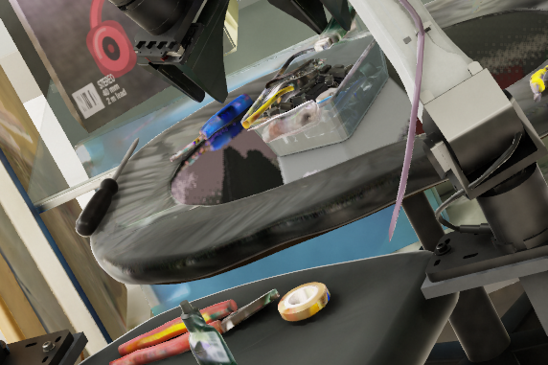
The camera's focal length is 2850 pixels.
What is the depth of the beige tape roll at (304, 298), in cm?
263.9
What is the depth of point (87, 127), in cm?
337.9
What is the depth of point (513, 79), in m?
2.839
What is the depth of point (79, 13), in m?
3.336
